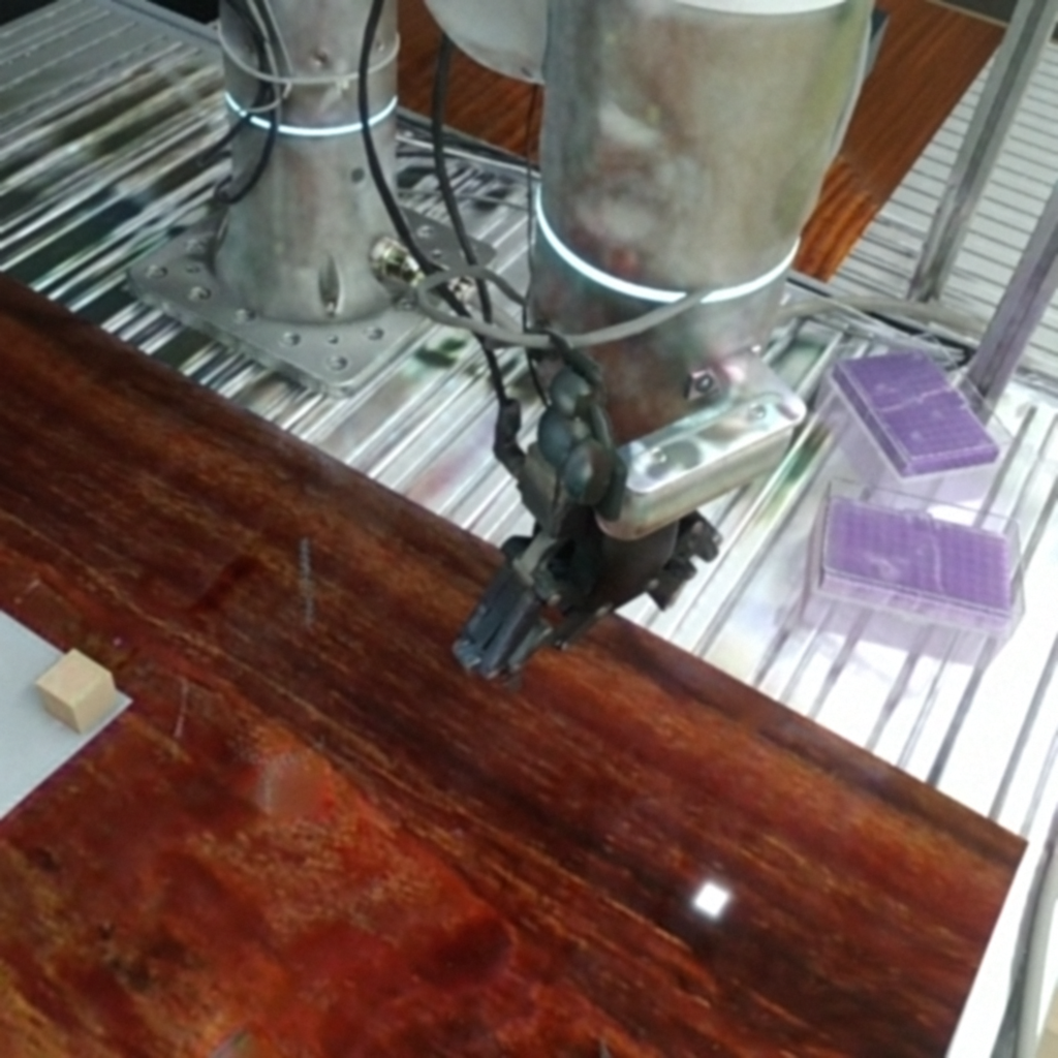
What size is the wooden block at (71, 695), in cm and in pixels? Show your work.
True size ~ 4.3 cm
Edge pixels: (51, 715), (103, 667)
Size in pixels = sqrt((103 - 51)**2 + (715 - 667)**2) = 71 px
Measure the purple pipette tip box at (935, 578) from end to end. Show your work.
True size ~ 13.8 cm
Edge pixels: (807, 549), (1024, 599)
Size in pixels = sqrt((1024 - 807)**2 + (599 - 549)**2) = 223 px
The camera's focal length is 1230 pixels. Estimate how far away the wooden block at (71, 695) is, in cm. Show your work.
Distance = focal length * true size / size in pixels = 1230 * 4.3 / 71 = 74.5 cm
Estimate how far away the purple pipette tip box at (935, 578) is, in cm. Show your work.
Distance = focal length * true size / size in pixels = 1230 * 13.8 / 223 = 76.1 cm
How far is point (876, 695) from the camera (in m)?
0.788
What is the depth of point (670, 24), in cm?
35.5
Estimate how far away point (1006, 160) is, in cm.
146.5
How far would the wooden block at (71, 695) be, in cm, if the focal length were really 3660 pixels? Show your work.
Distance = focal length * true size / size in pixels = 3660 * 4.3 / 71 = 221.7 cm
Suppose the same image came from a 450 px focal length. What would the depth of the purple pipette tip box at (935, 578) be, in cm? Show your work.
Distance = focal length * true size / size in pixels = 450 * 13.8 / 223 = 27.8 cm
